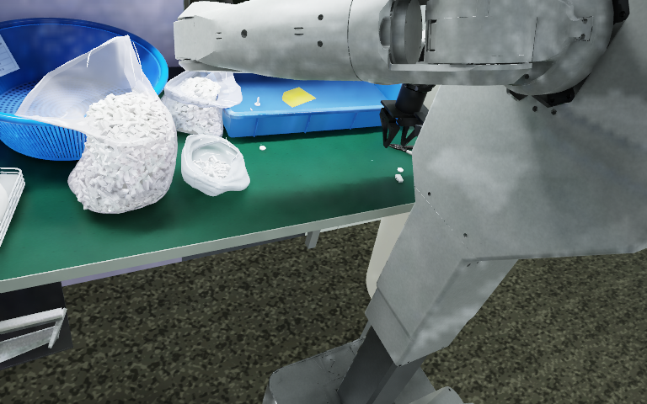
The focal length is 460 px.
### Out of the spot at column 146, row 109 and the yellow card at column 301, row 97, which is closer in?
the spot at column 146, row 109

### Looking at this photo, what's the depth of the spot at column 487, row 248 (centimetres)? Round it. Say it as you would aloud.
seventy-three centimetres

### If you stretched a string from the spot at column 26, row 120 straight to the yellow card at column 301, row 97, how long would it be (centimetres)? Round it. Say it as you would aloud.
seventy-one centimetres

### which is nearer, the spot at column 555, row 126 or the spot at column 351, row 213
the spot at column 555, row 126

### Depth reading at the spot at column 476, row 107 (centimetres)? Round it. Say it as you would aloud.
seventy centimetres

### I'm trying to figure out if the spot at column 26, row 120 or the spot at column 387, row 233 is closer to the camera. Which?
the spot at column 26, row 120

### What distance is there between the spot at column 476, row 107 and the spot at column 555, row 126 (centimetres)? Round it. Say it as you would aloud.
fourteen centimetres

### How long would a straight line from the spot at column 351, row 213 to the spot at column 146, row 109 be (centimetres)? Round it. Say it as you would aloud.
forty-seven centimetres

